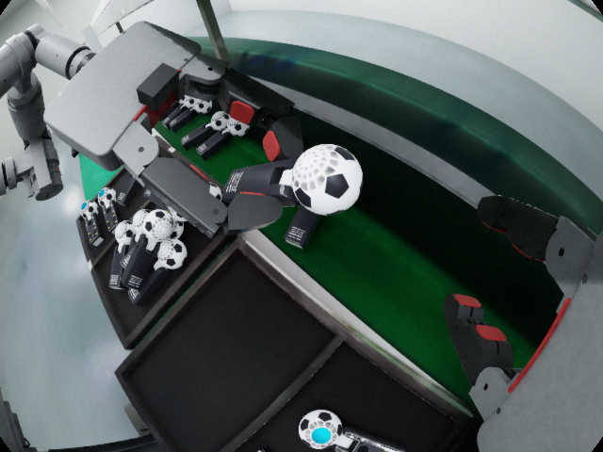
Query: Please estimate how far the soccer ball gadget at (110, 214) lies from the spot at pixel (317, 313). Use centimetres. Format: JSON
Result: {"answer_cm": 62.4}
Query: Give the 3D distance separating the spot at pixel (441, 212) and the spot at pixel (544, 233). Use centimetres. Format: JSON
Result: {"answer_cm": 39.7}
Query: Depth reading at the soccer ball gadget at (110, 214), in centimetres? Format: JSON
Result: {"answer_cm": 58.0}
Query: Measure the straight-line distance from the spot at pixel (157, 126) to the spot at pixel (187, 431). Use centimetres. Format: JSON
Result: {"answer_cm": 102.1}
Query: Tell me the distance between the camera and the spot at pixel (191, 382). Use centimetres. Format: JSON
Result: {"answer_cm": 38.0}
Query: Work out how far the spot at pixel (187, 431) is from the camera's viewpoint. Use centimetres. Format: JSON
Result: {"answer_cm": 32.9}
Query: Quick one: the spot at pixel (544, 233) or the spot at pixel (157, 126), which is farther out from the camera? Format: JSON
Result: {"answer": "spot at pixel (157, 126)"}
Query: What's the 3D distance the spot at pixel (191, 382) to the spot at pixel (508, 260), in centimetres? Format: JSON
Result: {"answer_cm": 68.8}
